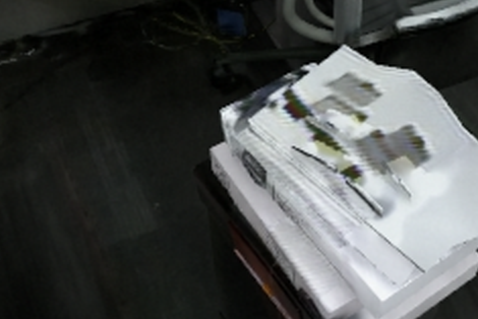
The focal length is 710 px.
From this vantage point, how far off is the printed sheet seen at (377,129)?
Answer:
89.5 centimeters
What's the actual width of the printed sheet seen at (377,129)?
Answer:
30.5 centimeters
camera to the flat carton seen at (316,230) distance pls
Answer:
83.2 centimeters
